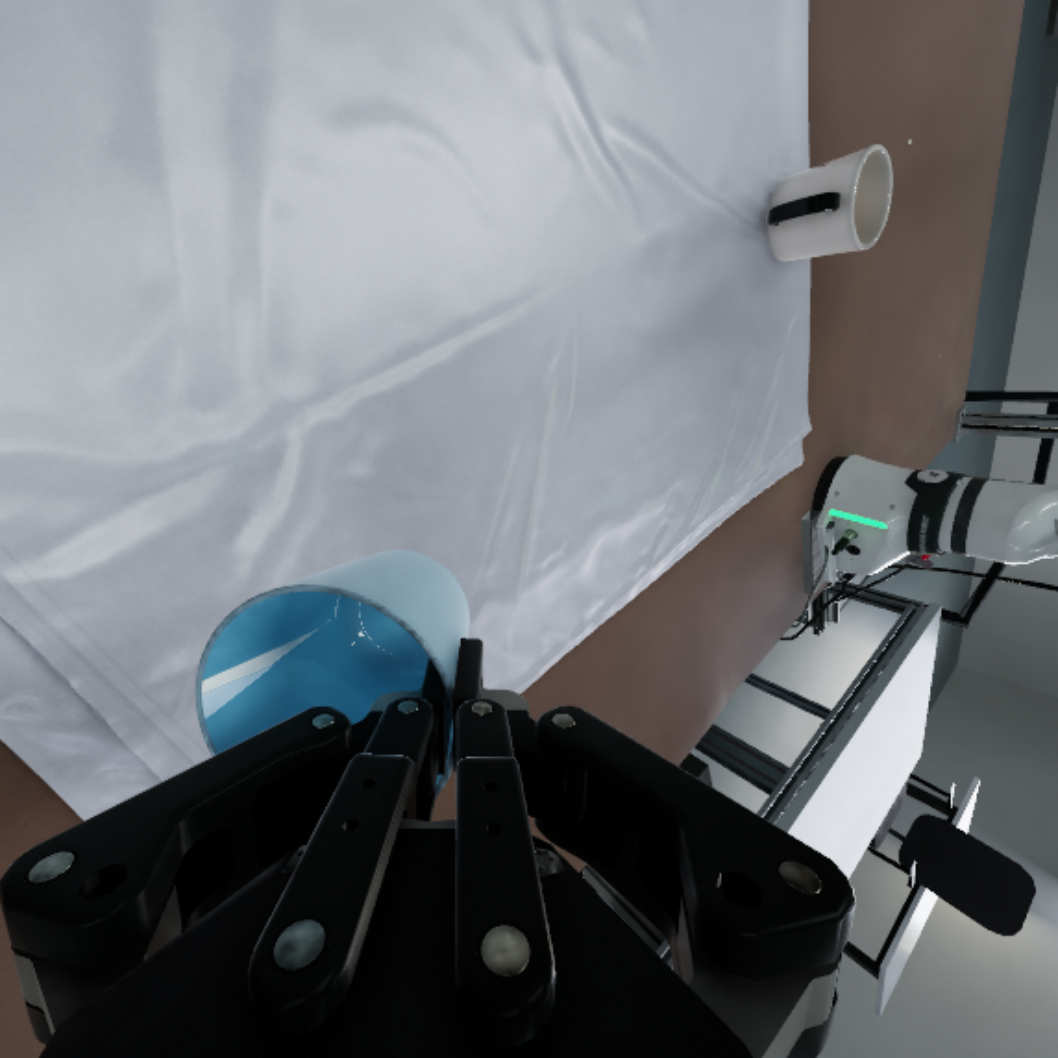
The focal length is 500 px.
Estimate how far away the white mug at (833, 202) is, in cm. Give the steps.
True span ≈ 14.2 cm
Opposite edges: (767, 212), (891, 194)
Span in pixels = sqrt((891 - 767)^2 + (212 - 194)^2) = 125 px
Distance = focal length * true span / span in pixels = 500 * 14.2 / 125 = 56.8 cm
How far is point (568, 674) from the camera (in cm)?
55.6
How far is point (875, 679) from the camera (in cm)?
139.2
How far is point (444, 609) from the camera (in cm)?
16.3
